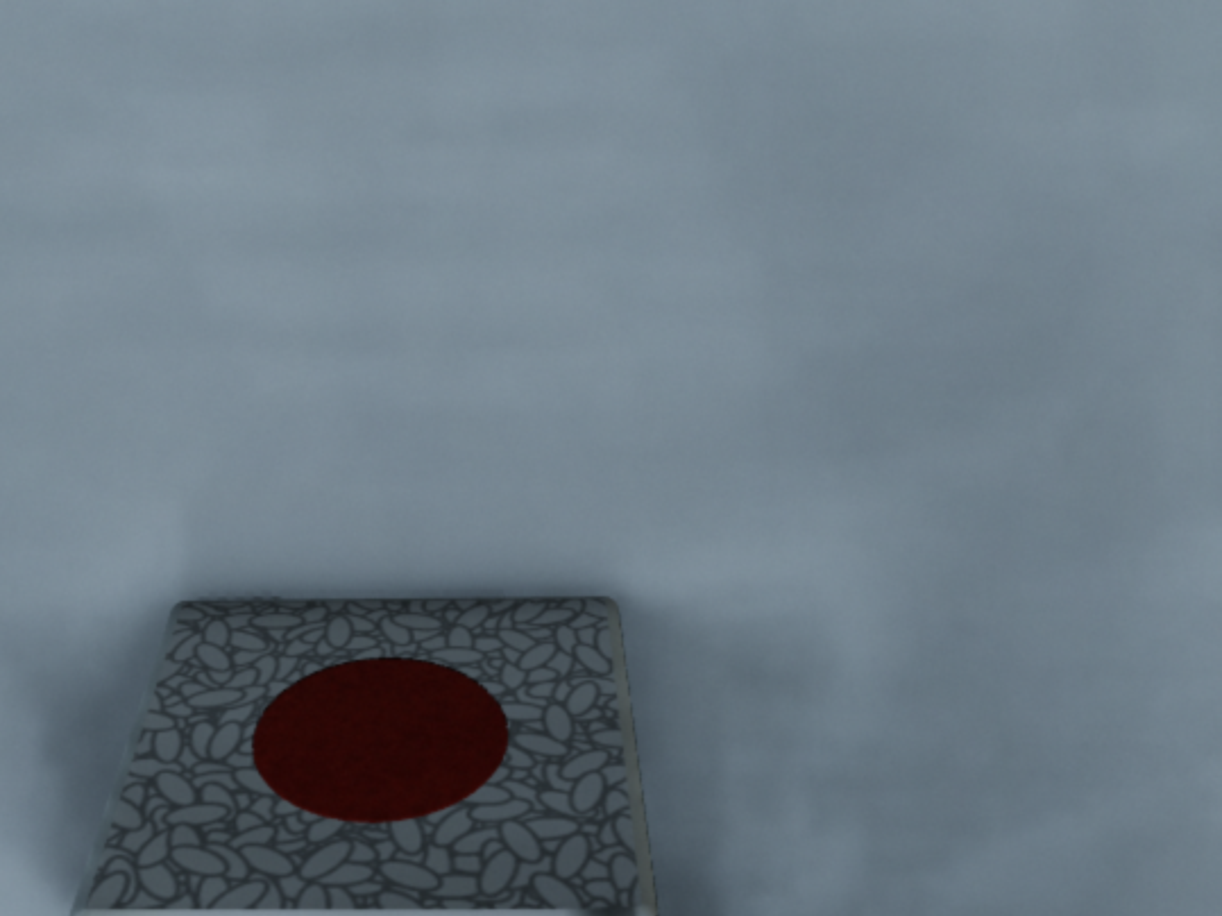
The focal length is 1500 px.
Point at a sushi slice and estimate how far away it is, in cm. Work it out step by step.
Pixel: (386, 858)
Endpoints: (83, 871), (652, 871)
Apparent span = 652 − 83 = 569 px
Physical span ≈ 3.7 cm
Distance = focal length × physical span / apparent span = 1500 × 3.7 / 569 = 9.8 cm
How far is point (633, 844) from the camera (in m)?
0.098
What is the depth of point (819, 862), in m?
0.140
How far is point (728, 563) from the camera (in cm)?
12.4
